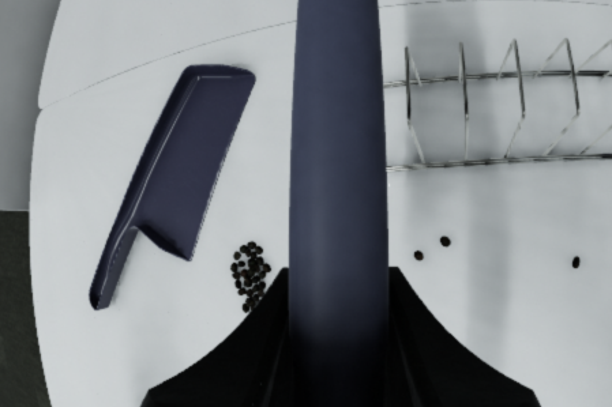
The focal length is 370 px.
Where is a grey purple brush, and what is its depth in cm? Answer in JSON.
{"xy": [326, 260], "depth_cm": 8.7}
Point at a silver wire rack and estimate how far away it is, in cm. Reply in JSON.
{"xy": [439, 78], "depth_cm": 30.9}
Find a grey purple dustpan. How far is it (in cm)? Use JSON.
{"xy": [194, 170], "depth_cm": 39.4}
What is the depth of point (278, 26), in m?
0.369
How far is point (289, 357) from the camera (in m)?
0.086
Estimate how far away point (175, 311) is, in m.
0.404
